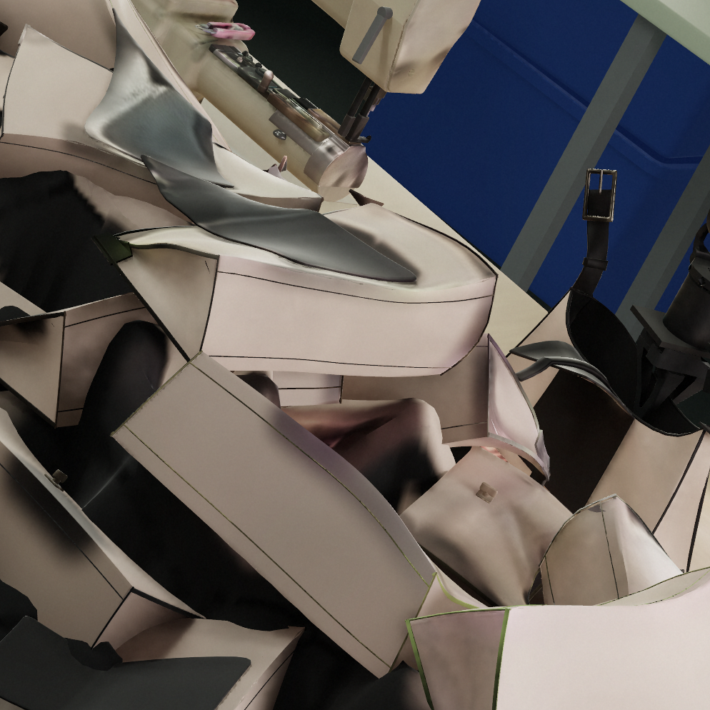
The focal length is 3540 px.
pixel [58, 230] to the beige bag at pixel [293, 288] dist	31 centimetres
pixel [278, 313] / pixel [163, 603] distance	26 centimetres
shallower of the beige bag at pixel [293, 288] and pixel [426, 11]	the beige bag at pixel [293, 288]
greater camera distance (pixel [278, 313], pixel [569, 294])	pixel [569, 294]
